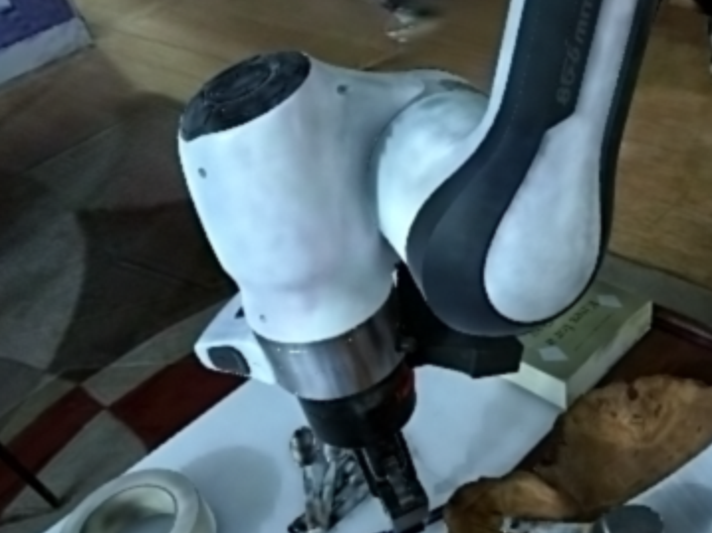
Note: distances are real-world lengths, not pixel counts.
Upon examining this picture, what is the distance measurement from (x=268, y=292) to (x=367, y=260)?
0.182ft

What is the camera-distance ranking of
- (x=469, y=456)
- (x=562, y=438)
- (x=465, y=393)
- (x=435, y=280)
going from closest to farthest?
1. (x=435, y=280)
2. (x=562, y=438)
3. (x=469, y=456)
4. (x=465, y=393)

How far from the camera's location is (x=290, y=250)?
397mm

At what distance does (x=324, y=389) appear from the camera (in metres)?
0.45

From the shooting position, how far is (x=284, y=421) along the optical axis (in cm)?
74.7

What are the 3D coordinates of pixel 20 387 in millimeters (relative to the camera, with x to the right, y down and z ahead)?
(-615, 237, 1564)

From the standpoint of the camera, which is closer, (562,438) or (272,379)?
(272,379)

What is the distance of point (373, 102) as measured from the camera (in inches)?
15.92

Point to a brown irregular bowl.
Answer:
[574, 478]

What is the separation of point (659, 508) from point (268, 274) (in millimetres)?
356

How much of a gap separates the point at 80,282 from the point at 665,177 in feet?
4.28

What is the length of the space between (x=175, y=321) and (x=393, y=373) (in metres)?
1.20

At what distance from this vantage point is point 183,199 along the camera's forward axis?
2.02 metres

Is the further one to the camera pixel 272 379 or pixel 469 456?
pixel 469 456

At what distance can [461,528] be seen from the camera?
542 millimetres

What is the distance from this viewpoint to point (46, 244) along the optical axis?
1981 mm

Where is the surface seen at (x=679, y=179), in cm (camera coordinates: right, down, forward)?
(71.2, -19.4, 163.0)

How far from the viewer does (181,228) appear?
1.90 meters

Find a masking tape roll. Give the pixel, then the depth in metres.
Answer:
[157,496], 0.676 metres
